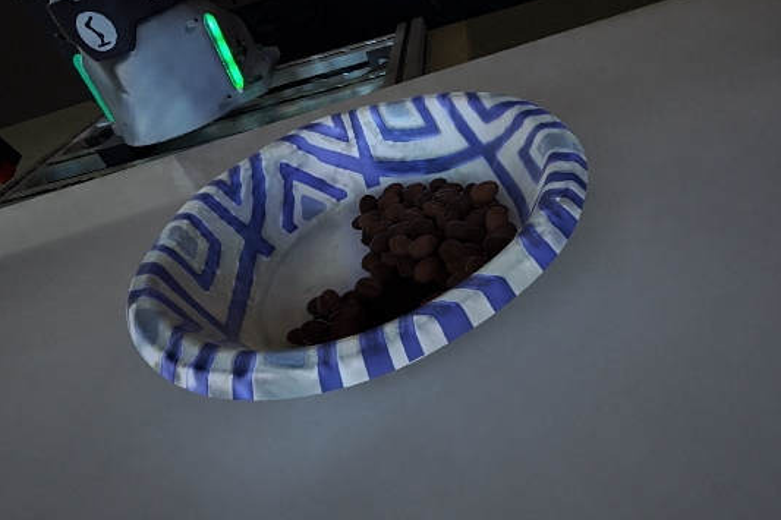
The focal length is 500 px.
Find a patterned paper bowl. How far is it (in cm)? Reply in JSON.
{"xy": [185, 293], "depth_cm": 16.1}
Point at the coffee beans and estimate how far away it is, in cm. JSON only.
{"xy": [371, 289], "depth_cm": 17.5}
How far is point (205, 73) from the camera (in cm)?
49.5
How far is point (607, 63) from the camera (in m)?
0.293
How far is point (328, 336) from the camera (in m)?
0.158
